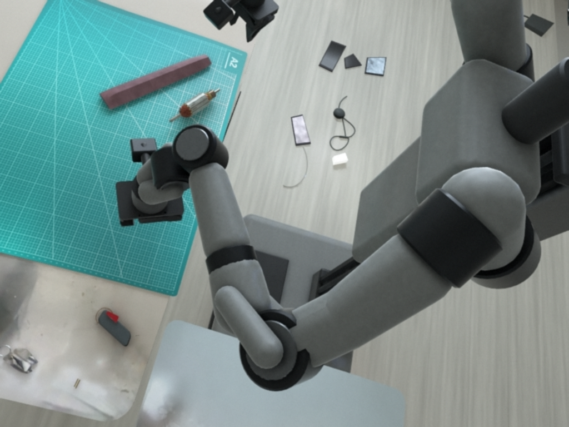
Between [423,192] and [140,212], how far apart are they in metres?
0.433

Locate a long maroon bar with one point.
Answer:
(163, 79)

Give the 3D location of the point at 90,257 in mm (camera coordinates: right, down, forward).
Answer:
(-354, 80, 819)

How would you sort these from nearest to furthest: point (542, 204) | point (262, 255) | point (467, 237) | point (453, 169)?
point (467, 237) < point (453, 169) < point (542, 204) < point (262, 255)

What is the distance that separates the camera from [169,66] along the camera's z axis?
99.6cm

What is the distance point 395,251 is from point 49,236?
0.648 meters

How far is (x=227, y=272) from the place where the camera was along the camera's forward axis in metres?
0.535

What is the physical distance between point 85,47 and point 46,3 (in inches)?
5.38

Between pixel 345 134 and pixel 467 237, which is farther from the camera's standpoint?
pixel 345 134

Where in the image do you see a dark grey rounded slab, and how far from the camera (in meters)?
(106,317), 0.782 meters

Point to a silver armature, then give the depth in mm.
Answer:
[184, 111], 952 mm

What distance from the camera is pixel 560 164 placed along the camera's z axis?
55.9 cm

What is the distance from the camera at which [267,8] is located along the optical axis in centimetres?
88.1

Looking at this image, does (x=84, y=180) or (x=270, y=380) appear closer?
(x=270, y=380)

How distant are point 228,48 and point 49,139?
455 millimetres

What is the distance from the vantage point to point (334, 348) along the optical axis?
473mm

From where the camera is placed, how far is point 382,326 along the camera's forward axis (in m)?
0.459

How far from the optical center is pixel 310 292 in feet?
4.861

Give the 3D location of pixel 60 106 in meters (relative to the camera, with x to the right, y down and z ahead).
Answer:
(-0.452, -0.216, 0.906)

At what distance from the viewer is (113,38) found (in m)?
0.996
